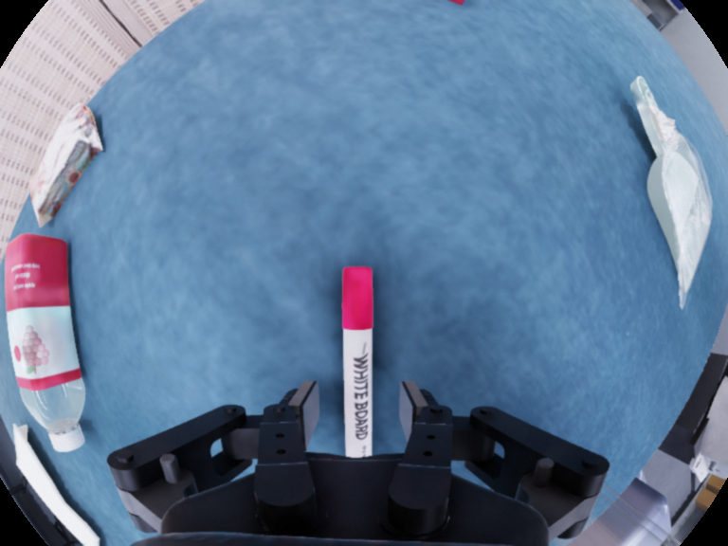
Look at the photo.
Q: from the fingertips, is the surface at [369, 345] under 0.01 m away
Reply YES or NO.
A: NO
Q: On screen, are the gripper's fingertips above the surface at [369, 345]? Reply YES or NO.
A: NO
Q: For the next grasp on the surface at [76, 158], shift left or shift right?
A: left
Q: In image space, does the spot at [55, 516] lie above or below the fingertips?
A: below
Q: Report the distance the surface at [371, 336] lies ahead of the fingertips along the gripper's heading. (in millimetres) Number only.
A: 14
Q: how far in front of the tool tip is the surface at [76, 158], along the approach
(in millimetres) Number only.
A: 10
